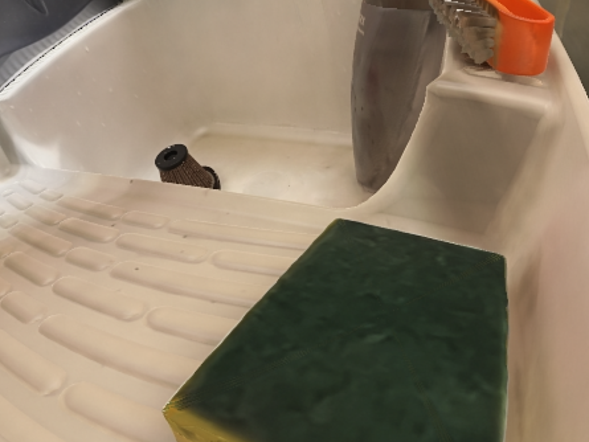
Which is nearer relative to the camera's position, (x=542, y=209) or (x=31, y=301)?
(x=542, y=209)

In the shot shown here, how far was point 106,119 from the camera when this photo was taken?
0.444 meters

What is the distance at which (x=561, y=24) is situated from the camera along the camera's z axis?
289 mm

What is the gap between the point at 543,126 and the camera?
124 millimetres

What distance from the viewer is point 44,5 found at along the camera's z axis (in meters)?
0.357

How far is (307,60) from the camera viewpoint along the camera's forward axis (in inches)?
17.62

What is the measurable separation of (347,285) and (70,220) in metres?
0.213

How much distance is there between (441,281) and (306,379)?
0.063m

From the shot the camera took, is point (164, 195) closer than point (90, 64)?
Yes

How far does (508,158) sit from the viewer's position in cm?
14.1

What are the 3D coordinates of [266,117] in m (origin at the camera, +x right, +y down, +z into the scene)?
(-0.044, -0.158, 0.544)

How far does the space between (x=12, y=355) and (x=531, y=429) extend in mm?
191

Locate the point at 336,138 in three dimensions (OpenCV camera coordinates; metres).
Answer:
(0.059, -0.118, 0.513)

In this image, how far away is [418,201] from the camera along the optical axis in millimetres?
178

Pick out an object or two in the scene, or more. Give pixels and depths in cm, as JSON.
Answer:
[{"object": "orange scrub brush", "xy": [466, 3], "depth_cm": 13.2}, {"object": "dark dustpan", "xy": [16, 3], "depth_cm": 32.7}]

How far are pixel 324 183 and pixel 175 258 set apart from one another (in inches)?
12.05

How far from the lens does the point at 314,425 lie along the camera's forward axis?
2.89 inches

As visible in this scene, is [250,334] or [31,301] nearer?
[250,334]
